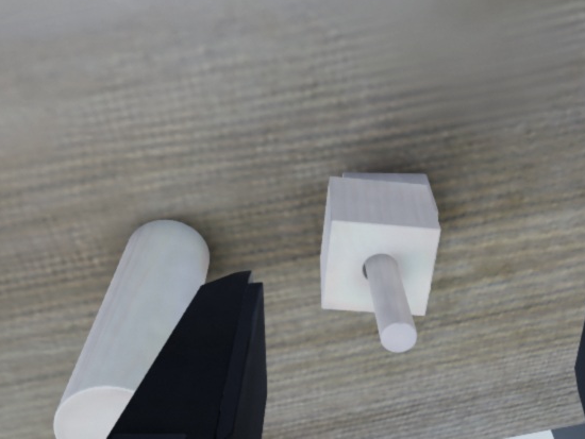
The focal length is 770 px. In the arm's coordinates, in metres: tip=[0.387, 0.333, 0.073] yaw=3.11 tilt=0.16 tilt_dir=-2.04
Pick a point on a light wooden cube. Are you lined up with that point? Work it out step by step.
Light wooden cube: at (363, 204)
Where the gripper would land: (370, 75)
Offset right in the picture: about -0.006 m
Offset up in the picture: about -0.023 m
Picture right, in the arm's axes = (cos(yaw), sin(yaw)) = (cos(3.11), sin(3.11)) = (-1.000, 0.032)
Picture up, in the arm's axes = (-sin(yaw), cos(yaw)) = (-0.032, -1.000)
Move = offset right * picture right + offset up * picture up = -0.006 * (-1.000, 0.032) + (-0.023) * (-0.032, -1.000) = (0.007, 0.023) m
Target = tip + move = (0.387, 0.333) + (0.007, 0.023) = (0.394, 0.356) m
Length of the move = sqrt(0.007^2 + 0.023^2) = 0.024 m
Lined up (within 0.02 m)? 0.024 >= 0.02, so no
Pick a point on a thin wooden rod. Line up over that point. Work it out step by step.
Thin wooden rod: at (399, 332)
Where the gripper would land: (370, 75)
Offset right in the picture: about 0.000 m
Offset up in the picture: about -0.035 m
Picture right, in the arm's axes = (cos(yaw), sin(yaw)) = (cos(3.11), sin(3.11)) = (-1.000, 0.032)
Picture up, in the arm's axes = (-sin(yaw), cos(yaw)) = (-0.032, -1.000)
Move = offset right * picture right + offset up * picture up = 0.000 * (-1.000, 0.032) + (-0.035) * (-0.032, -1.000) = (0.001, 0.035) m
Target = tip + move = (0.387, 0.333) + (0.001, 0.035) = (0.388, 0.368) m
Length of the move = sqrt(0.001^2 + 0.035^2) = 0.035 m
Already lined up (within 0.02 m)? 0.035 >= 0.02, so no
